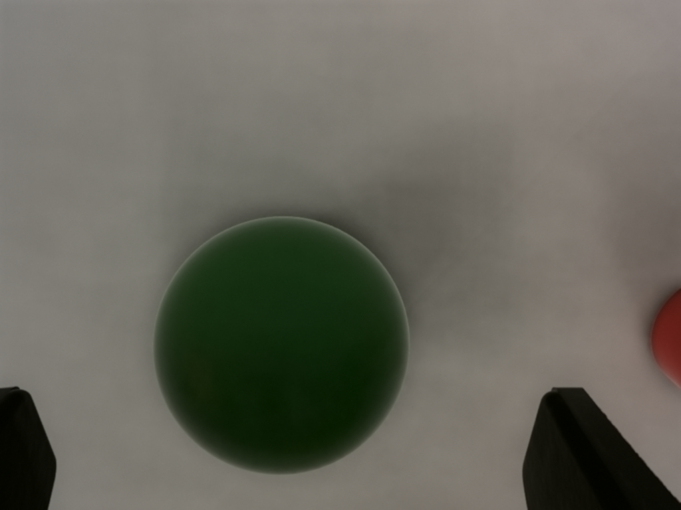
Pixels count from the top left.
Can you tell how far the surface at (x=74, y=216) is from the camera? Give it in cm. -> 12.4
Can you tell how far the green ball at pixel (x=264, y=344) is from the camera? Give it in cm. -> 8.5
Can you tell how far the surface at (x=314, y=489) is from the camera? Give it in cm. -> 14.2
